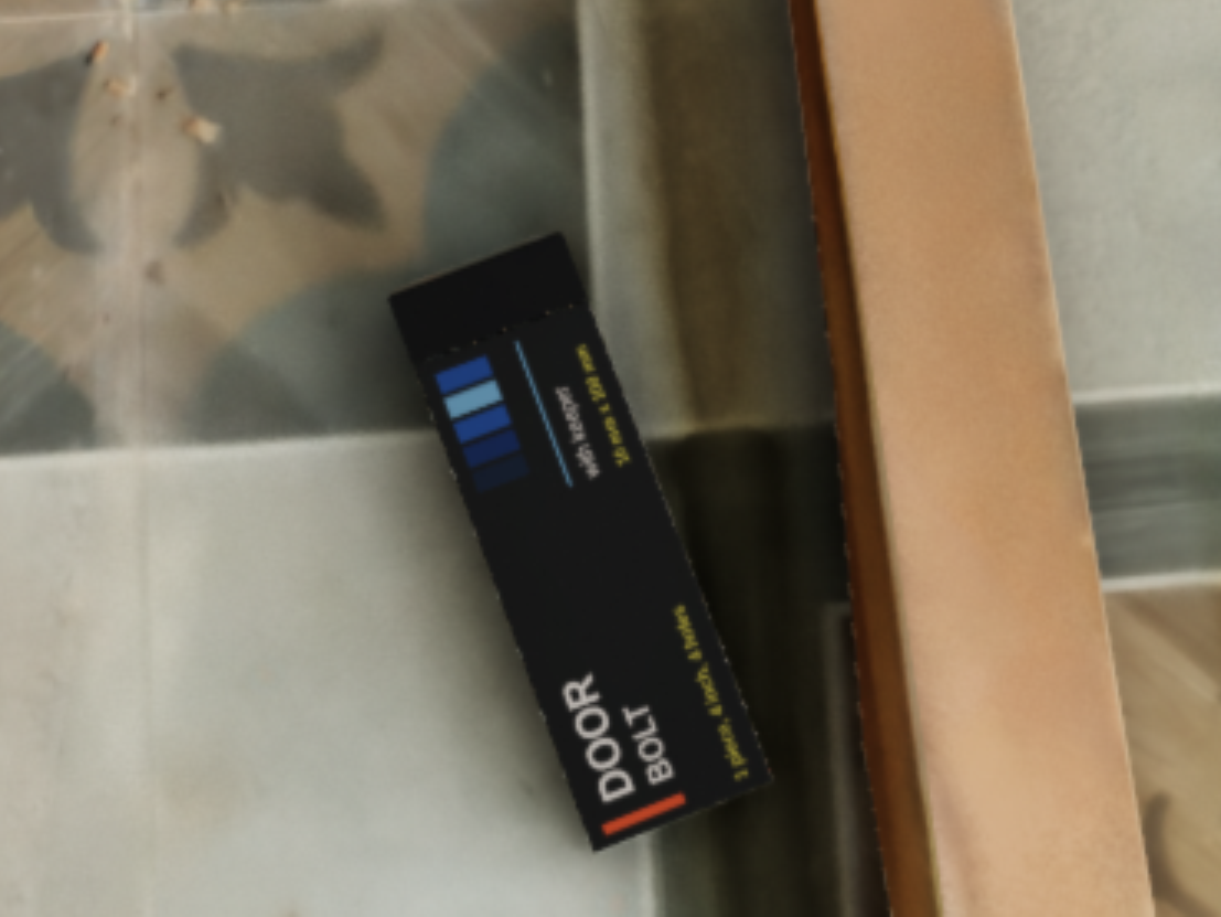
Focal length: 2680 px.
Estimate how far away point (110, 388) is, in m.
0.706
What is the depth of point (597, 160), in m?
0.728
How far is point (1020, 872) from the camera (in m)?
0.664
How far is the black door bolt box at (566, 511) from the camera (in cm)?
68.9
